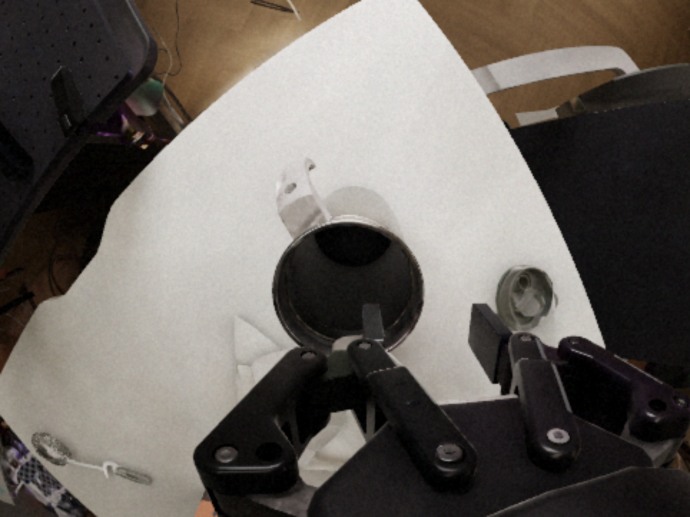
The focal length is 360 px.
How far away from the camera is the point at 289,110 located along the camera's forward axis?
38.9cm

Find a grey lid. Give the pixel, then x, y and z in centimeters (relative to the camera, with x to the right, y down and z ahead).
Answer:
[518, 308], at (21.8, 6.2, 41.6)

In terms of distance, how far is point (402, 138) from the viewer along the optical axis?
39.2 cm

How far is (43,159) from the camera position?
323 millimetres

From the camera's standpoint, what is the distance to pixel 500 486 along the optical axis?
59 mm

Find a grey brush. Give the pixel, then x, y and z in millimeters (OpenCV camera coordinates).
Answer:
(53,453), at (-622, 390, 509)

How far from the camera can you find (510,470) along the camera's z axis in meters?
0.062

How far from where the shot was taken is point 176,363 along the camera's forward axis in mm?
477

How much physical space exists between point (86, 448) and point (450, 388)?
0.727 meters

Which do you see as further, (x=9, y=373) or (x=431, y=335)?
(x=9, y=373)

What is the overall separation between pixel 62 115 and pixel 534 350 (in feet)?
1.440

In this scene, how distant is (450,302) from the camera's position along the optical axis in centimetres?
43.9

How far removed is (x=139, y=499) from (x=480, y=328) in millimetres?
826

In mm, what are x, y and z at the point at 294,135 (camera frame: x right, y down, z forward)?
(-59, -140, 396)

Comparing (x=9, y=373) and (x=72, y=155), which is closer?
(x=72, y=155)

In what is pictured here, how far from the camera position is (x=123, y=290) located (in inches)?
17.81

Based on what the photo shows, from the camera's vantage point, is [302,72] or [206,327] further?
[206,327]

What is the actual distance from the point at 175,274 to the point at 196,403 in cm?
20.5

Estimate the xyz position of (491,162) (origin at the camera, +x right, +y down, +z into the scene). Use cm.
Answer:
(17.1, -11.5, 39.4)
